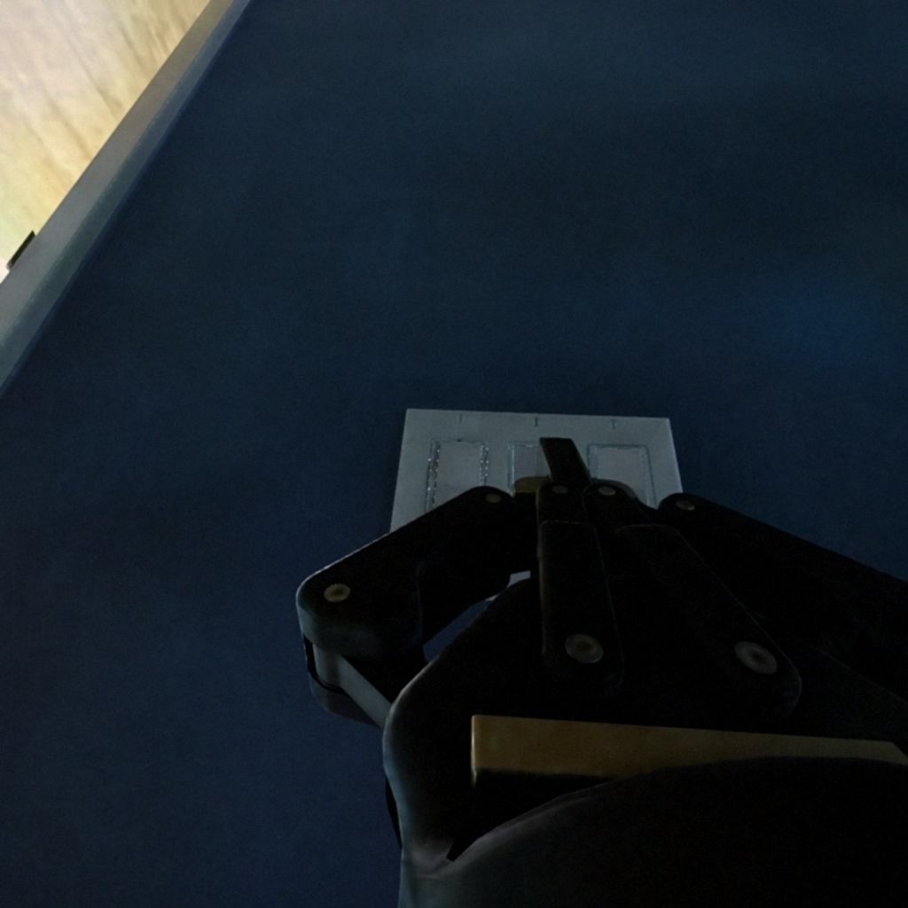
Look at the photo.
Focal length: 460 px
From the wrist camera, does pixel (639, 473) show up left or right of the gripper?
Right
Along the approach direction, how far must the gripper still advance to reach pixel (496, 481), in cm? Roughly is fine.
8 cm
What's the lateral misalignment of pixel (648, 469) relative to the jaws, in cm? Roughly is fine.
7 cm to the right
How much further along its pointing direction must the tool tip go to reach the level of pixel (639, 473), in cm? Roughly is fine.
8 cm
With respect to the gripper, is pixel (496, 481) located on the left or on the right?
Left
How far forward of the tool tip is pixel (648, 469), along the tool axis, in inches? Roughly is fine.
3 in
